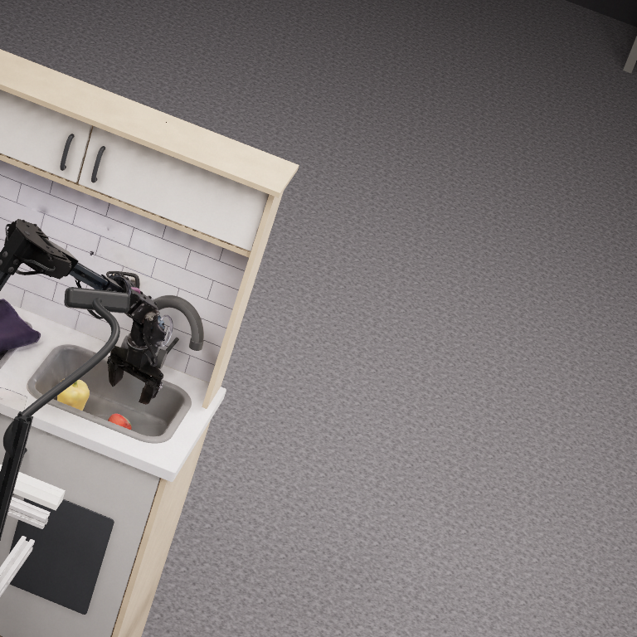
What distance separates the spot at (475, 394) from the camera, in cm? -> 488 centimeters
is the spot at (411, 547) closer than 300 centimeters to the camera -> Nope
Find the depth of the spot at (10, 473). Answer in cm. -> 277 centimeters
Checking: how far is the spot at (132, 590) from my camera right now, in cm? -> 330 centimeters
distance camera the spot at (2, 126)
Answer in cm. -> 323 centimeters
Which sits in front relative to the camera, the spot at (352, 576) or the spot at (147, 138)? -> The spot at (147, 138)
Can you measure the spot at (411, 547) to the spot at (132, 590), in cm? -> 110 centimeters
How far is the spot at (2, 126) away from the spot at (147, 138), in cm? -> 25 centimeters
